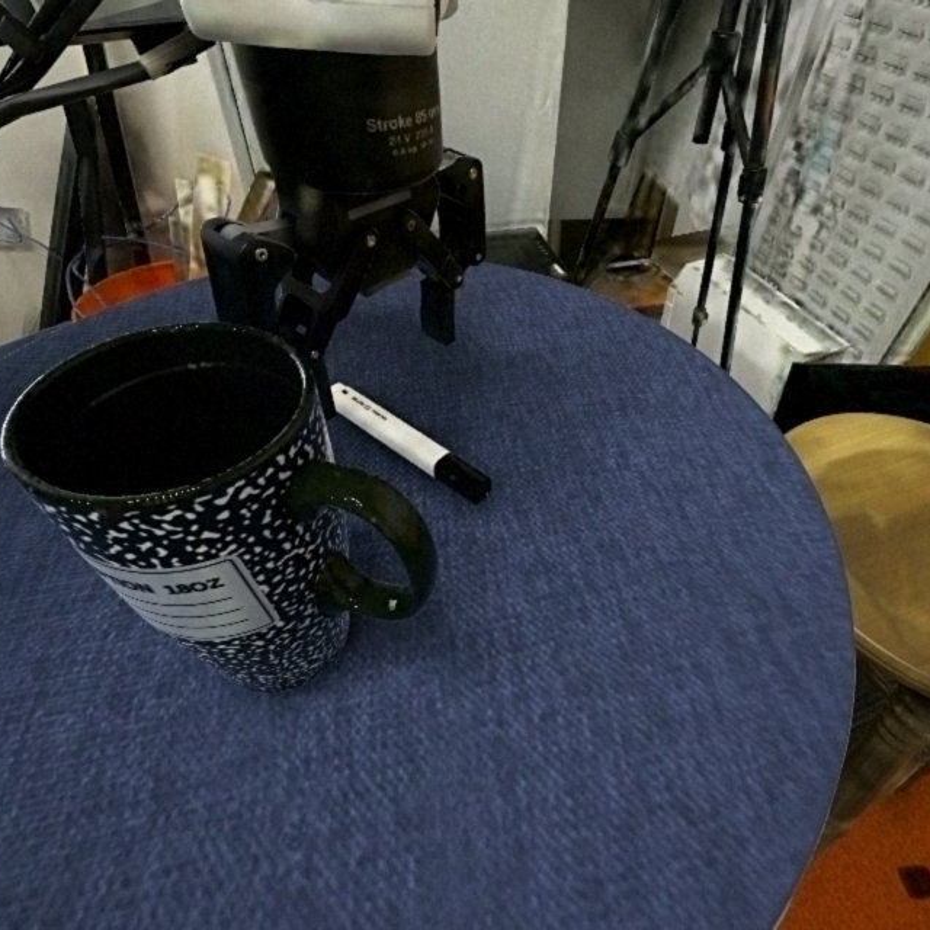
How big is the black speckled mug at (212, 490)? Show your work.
True span ≈ 16.1 cm
Endpoints: (102, 341), (336, 656)
Apparent span = √((336 − 102)² + (656 − 341)²) = 392 px
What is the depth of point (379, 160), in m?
0.220
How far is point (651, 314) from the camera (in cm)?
169.8
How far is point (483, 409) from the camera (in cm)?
42.6
